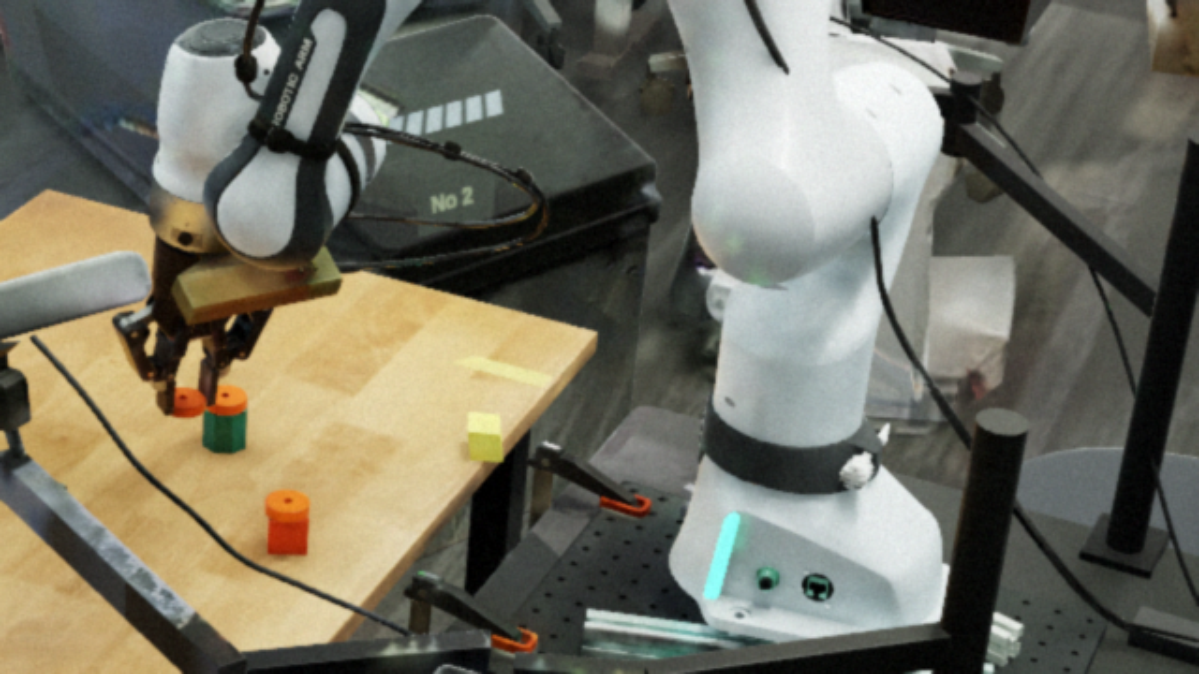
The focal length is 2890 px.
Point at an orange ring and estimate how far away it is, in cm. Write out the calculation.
Position in the image: (283, 502)
Endpoints: (264, 506), (310, 506)
Span in the image = 310 - 264 = 46 px
Actual span ~ 3.7 cm
Distance from the camera = focal length * actual span / span in the image = 2890 * 3.7 / 46 = 232.5 cm
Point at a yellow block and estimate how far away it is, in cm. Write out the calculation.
Position in the image: (488, 444)
Endpoints: (485, 414), (485, 460)
Span in the image = 460 - 414 = 46 px
Actual span ~ 4.1 cm
Distance from the camera = focal length * actual span / span in the image = 2890 * 4.1 / 46 = 257.6 cm
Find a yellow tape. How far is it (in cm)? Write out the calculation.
Position in the image: (512, 371)
Endpoints: (465, 361), (554, 383)
Span in the image = sqrt((554 - 465)**2 + (383 - 361)**2) = 92 px
Actual span ~ 8.7 cm
Distance from the camera = focal length * actual span / span in the image = 2890 * 8.7 / 92 = 273.3 cm
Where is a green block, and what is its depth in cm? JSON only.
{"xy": [231, 442], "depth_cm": 248.4}
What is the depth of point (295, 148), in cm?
212.4
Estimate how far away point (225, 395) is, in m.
2.487
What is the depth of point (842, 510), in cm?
208.4
